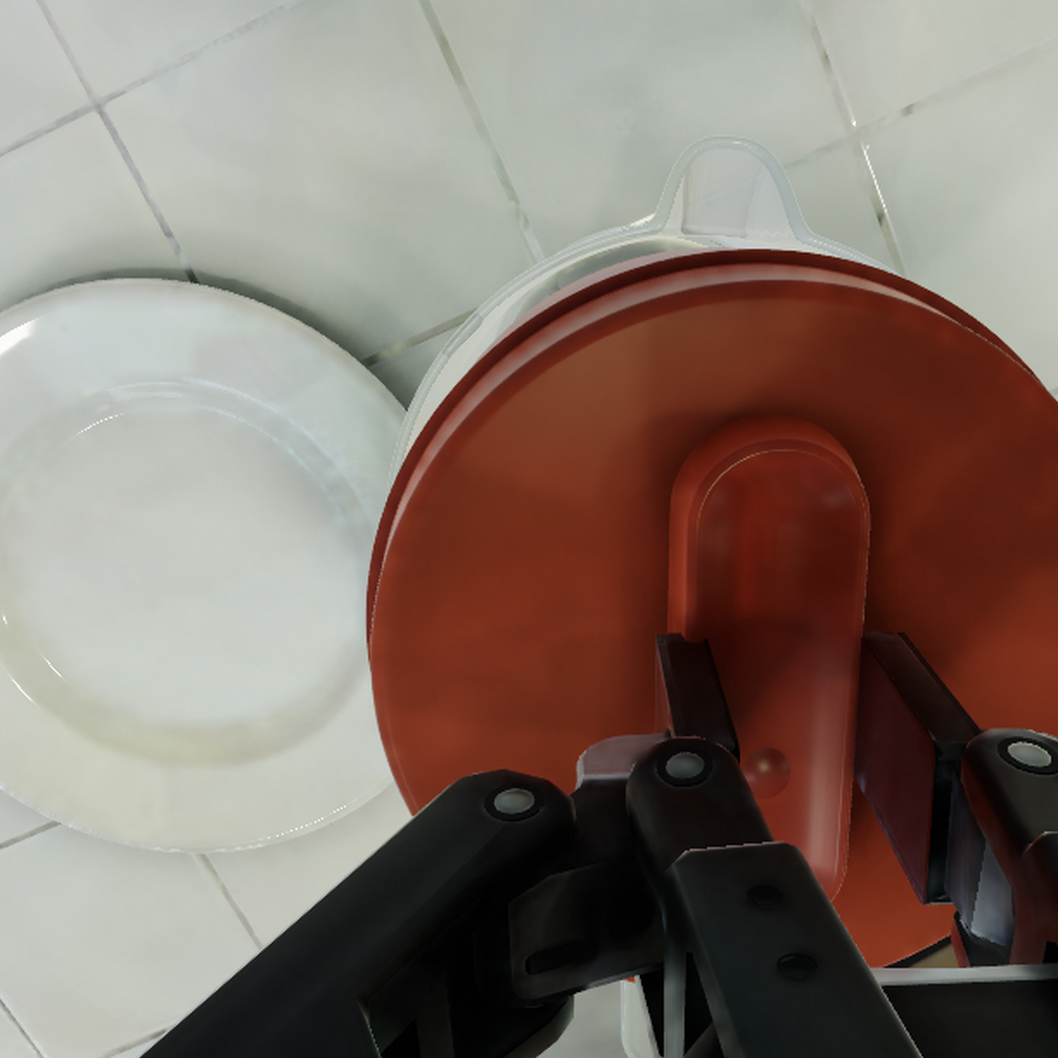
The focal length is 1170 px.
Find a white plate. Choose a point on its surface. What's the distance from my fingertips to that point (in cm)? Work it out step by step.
Where the fingertips would meet: at (773, 693), depth ≈ 17.3 cm
White plate: at (203, 656), depth ≈ 43.5 cm
Ahead = object depth - fingertip depth = 43.5 - 17.3 = 26.2 cm
Right of the fingertips ≈ -17.3 cm
Down from the fingertips ≈ 1.8 cm
Straight-line distance = sqrt(ahead^2 + right^2 + down^2) = sqrt(26.2^2 + (-17.3)^2 + 1.8^2) = 31.4 cm
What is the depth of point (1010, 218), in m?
0.401
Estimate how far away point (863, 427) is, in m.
0.166
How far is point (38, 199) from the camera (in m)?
0.394
